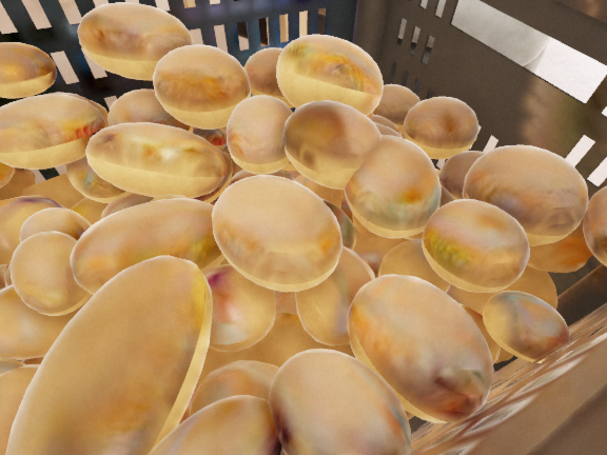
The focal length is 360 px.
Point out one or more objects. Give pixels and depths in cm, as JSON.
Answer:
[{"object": "potato", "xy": [25, 131], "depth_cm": 20.5}]

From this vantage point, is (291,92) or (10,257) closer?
(291,92)

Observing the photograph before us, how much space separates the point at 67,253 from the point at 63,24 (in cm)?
16.7

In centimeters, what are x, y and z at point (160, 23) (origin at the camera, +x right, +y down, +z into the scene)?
(-8.4, -12.2, 22.4)

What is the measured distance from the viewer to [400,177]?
0.159m

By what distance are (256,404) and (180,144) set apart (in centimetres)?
14.8

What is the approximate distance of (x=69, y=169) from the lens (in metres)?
0.240

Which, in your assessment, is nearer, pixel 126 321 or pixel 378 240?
pixel 126 321

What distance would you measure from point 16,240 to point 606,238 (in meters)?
0.311

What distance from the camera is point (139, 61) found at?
22.6 centimetres

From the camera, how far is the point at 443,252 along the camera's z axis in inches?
5.84

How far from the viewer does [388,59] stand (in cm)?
33.7

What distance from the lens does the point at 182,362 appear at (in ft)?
0.403

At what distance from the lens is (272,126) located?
187mm

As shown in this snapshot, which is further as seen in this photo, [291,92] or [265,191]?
[291,92]

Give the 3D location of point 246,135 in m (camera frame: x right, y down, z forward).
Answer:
(-0.028, -0.046, 0.185)

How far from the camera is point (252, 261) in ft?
0.459

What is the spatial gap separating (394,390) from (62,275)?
0.468ft
